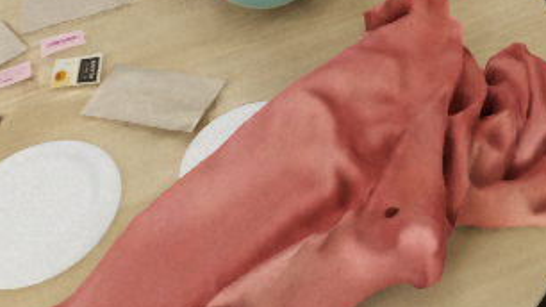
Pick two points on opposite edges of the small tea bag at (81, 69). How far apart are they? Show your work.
True span ≈ 6.7 cm
Edges: (52, 74), (101, 67)
Span in pixels = √((101 - 52)² + (74 - 67)²) = 49 px
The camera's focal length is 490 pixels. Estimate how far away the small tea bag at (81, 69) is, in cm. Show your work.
Distance = focal length · true span / span in pixels = 490 · 6.7 / 49 = 67.0 cm
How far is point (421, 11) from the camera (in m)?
0.562
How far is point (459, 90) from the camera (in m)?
0.507
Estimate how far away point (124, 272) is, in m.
0.449
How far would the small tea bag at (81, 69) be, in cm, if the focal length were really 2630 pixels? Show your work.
Distance = focal length · true span / span in pixels = 2630 · 6.7 / 49 = 359.6 cm
